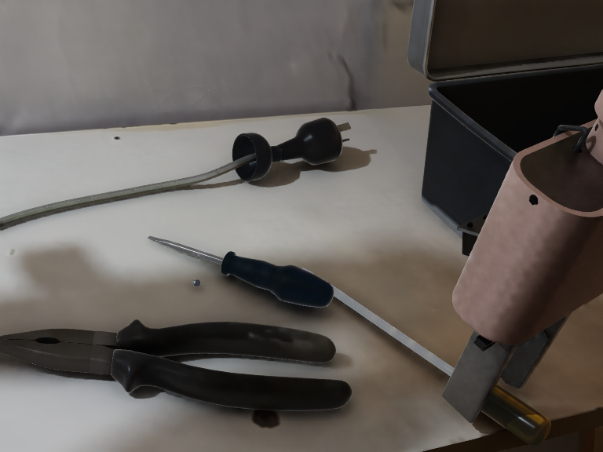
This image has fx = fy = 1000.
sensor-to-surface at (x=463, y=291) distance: 52.9 cm.
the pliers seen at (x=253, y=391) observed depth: 59.8 cm.
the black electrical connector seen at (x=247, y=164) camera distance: 84.0 cm.
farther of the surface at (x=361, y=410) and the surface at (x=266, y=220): The surface at (x=266, y=220).
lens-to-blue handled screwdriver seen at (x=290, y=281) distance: 68.9 cm.
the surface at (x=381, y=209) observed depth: 82.7 cm.
